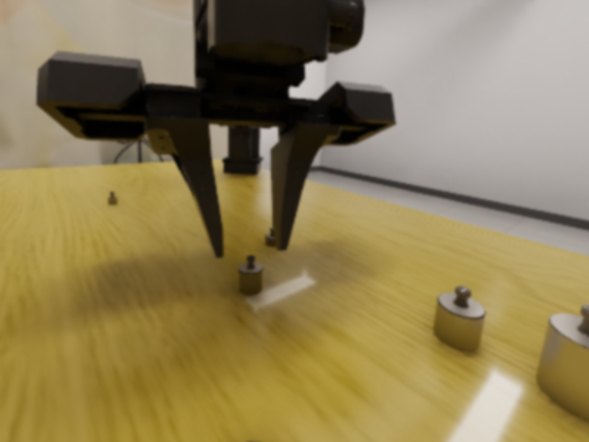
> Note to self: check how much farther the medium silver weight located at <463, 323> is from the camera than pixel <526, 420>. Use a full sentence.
The range offset of the medium silver weight located at <463, 323> beyond pixel <526, 420> is 2.5 centimetres.
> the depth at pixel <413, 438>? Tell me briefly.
Pixel <413, 438> sits 10.8 centimetres from the camera.
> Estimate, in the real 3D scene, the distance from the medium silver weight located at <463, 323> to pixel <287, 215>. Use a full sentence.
The real-world distance between the medium silver weight located at <463, 323> and pixel <287, 215> is approximately 9.9 centimetres.
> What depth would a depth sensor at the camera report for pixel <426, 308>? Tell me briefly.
The camera sees pixel <426, 308> at a depth of 17.5 centimetres.
